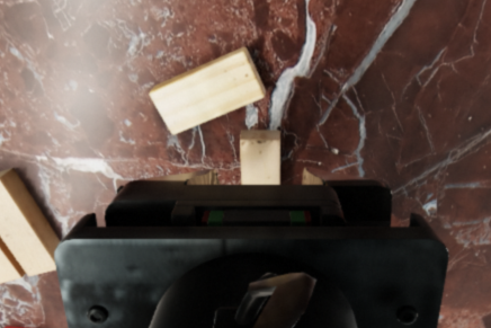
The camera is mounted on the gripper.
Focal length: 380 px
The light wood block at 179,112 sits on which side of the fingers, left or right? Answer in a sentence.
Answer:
Relative to the gripper, the light wood block at 179,112 is on the left.
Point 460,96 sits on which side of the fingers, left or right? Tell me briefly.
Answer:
Relative to the gripper, point 460,96 is on the right.
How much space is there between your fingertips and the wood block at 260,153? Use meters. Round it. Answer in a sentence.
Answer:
From the fingertips, the distance to the wood block at 260,153 comes to 0.03 meters.
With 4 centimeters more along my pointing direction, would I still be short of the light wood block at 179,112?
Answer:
Nope
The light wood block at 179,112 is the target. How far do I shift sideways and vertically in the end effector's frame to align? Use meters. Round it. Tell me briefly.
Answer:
You'd move 0.05 meters left and 0.03 meters up.
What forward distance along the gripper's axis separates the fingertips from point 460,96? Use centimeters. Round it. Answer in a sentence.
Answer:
Ignoring sideways offset, point 460,96 is ahead of the fingertips along the tool axis by 4 centimeters.
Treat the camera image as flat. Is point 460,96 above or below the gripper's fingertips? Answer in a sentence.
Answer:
Point 460,96 appears above the gripper's fingertips in the camera image.
